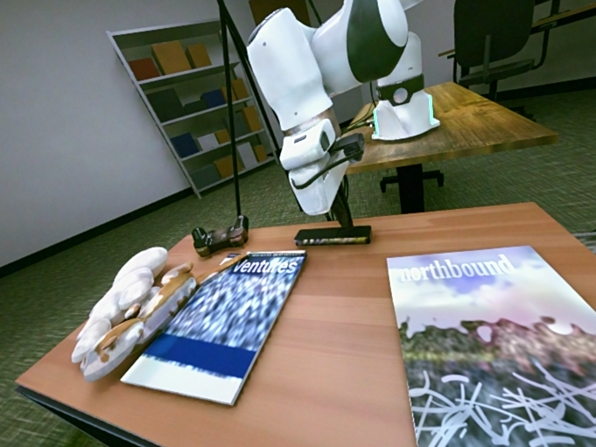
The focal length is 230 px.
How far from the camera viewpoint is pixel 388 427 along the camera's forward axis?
214 millimetres

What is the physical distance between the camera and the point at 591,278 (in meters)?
0.261

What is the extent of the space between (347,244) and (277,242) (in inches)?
7.01

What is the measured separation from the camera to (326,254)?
0.457 meters

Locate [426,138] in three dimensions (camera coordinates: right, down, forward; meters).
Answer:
(0.349, -0.229, 0.587)

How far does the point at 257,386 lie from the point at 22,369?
167.8 cm

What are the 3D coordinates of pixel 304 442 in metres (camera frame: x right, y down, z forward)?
(0.007, 0.212, 0.225)

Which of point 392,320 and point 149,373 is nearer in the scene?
point 392,320

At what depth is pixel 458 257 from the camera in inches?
13.42

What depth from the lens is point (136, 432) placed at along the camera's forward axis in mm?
285

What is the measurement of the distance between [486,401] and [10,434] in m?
1.538

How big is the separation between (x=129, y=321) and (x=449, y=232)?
56.1 centimetres

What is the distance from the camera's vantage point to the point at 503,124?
1.667 feet

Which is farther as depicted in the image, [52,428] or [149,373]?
[52,428]

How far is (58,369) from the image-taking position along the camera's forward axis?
1.377 feet

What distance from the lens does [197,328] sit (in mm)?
380

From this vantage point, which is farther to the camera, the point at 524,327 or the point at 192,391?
the point at 192,391
